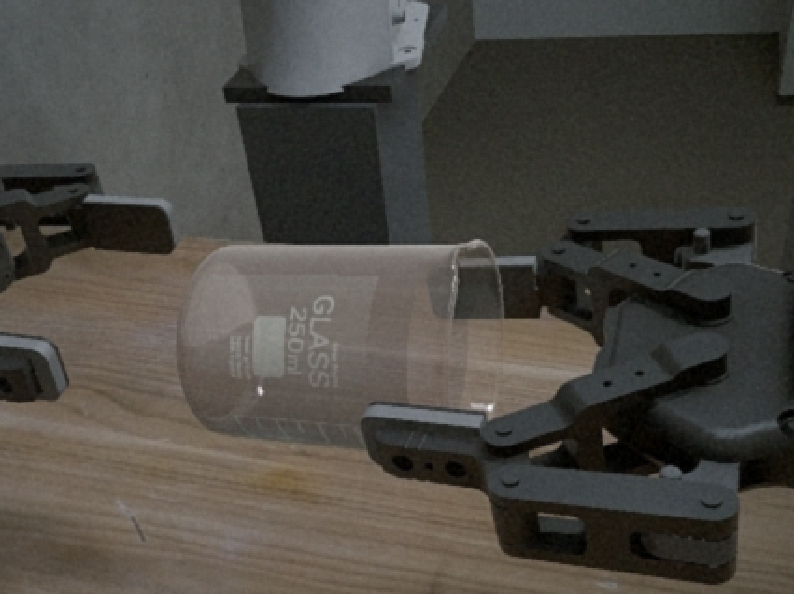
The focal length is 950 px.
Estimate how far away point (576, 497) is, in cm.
23.7
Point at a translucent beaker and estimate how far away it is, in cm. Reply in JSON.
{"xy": [262, 322], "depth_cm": 30.2}
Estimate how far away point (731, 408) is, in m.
0.25
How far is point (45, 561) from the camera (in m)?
0.50
